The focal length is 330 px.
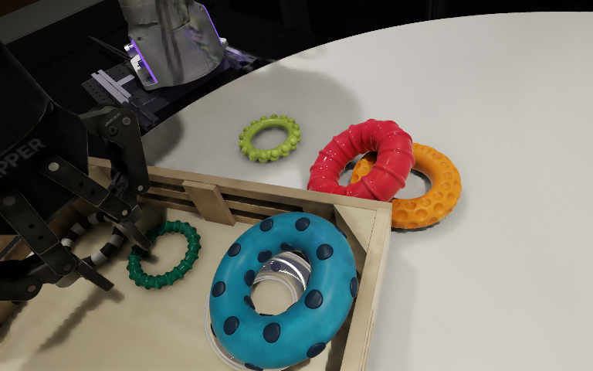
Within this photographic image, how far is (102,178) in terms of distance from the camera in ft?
1.03

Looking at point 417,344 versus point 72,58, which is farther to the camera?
point 72,58

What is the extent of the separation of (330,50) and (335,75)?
6.6cm

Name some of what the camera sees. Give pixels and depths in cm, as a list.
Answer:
- light green ring [254,153]: 33.8 cm
- red ring [387,138]: 25.3 cm
- dark green ring [135,274]: 26.8 cm
- orange ring [438,169]: 27.0 cm
- blue ring [245,261]: 21.7 cm

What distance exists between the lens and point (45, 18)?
3.186 feet

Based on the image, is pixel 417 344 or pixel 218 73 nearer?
pixel 417 344

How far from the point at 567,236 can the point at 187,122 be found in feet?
1.29

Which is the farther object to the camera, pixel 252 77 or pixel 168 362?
pixel 252 77

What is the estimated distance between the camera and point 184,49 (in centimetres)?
56.4

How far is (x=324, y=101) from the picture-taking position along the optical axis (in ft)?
1.29

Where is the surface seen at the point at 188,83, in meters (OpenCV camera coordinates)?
(-0.213, -0.200, 0.657)

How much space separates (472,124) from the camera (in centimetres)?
32.6

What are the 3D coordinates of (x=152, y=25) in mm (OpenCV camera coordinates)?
(-230, -255, 531)

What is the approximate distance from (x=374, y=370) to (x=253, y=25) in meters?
0.85

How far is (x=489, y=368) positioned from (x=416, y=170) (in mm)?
161

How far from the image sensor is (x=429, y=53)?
42.0 centimetres

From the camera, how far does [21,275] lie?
191 millimetres

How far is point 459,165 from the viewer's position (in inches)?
11.67
